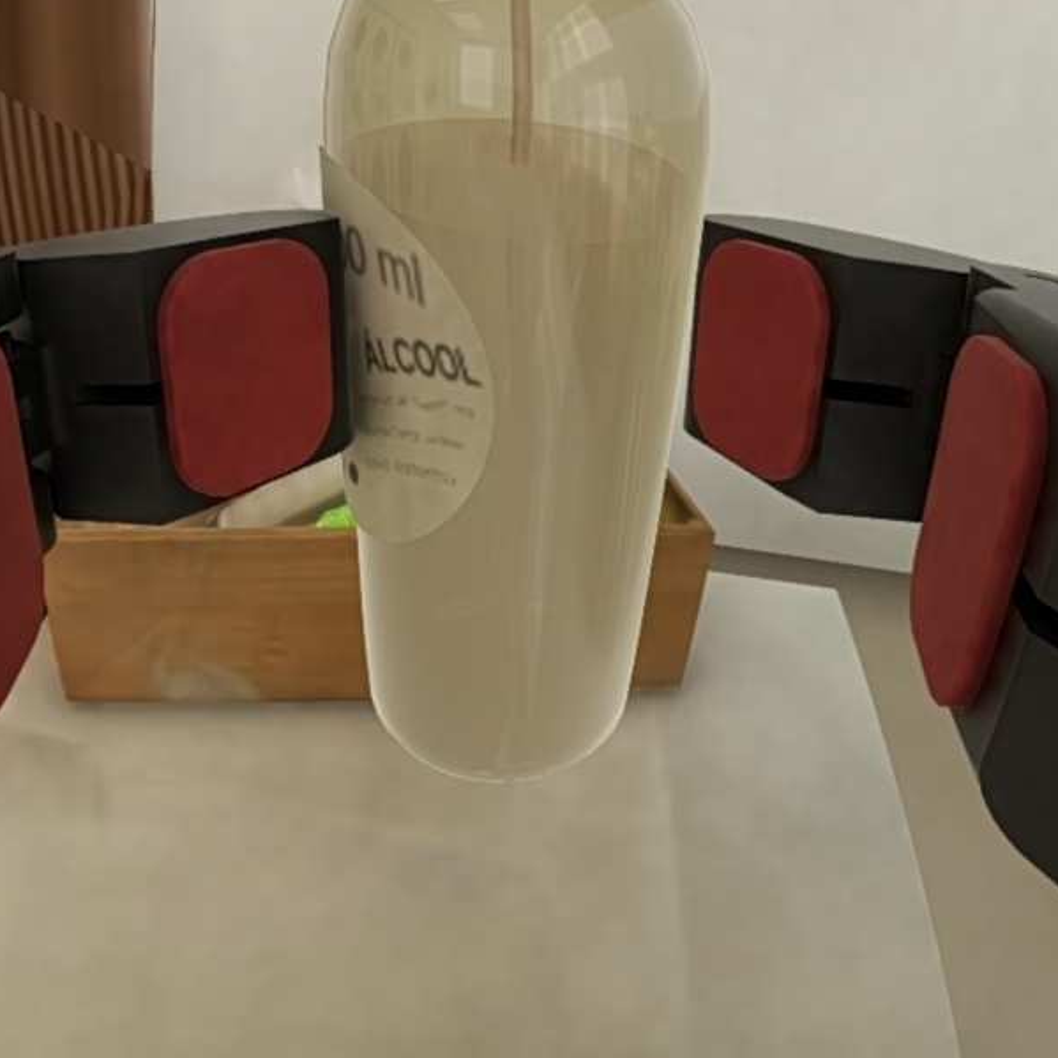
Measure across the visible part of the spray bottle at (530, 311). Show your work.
Physical span ≈ 5.5 cm
Opposite edges: (346, 294), (688, 327)
Span in pixels = √((688 − 346)² + (327 − 294)²) = 344 px
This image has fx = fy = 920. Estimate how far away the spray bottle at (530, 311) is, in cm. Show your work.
Distance from the camera = focal length × physical span ÷ span in pixels = 920 × 5.5 ÷ 344 = 14.7 cm
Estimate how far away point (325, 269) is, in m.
0.133
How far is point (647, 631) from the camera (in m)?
0.320
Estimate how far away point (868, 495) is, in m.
0.124
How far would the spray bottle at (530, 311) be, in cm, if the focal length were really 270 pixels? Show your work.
Distance from the camera = focal length × physical span ÷ span in pixels = 270 × 5.5 ÷ 344 = 4.3 cm
